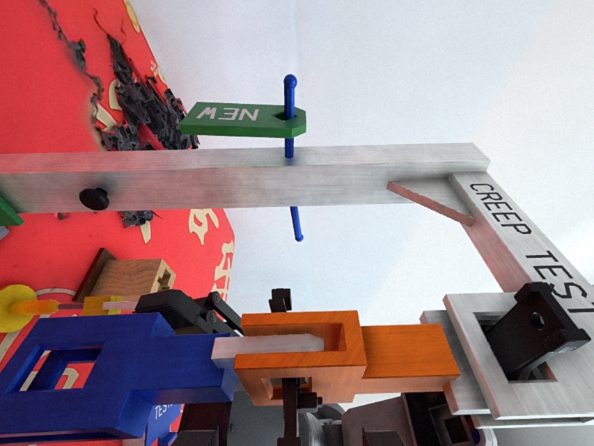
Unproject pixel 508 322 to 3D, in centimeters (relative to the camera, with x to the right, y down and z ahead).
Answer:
(6.4, 3.0, 7.8)

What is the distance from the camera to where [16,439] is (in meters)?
0.08

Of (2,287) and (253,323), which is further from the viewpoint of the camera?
(2,287)

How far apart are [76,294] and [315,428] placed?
11.42 inches

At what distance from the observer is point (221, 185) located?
0.15 m

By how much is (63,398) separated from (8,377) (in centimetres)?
2.0

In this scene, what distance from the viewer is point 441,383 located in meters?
0.08

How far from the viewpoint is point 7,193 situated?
6.34 inches

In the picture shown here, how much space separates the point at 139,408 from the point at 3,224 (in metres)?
0.17

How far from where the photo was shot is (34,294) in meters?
0.26

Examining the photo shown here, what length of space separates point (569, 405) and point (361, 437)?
165mm

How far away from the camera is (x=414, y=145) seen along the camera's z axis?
0.16 meters

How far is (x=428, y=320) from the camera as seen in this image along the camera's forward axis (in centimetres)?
9.0

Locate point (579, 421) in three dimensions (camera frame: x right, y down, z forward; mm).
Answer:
(80, 56, 72)

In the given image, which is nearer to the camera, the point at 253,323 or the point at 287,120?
the point at 253,323

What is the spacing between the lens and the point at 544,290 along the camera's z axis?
67 mm

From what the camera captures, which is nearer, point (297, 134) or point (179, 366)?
point (179, 366)
